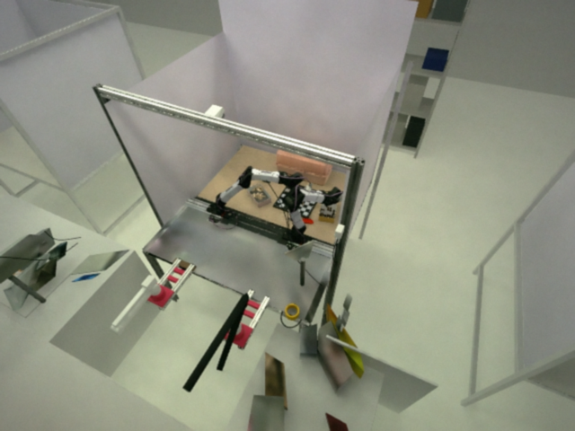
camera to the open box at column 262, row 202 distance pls 2.3 metres
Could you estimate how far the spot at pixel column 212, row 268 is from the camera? 2.0 metres
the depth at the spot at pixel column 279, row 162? 2.4 metres
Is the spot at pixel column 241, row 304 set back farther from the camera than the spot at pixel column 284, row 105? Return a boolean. false
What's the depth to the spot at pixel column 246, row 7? 2.0 metres
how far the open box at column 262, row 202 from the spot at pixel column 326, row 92 0.9 metres
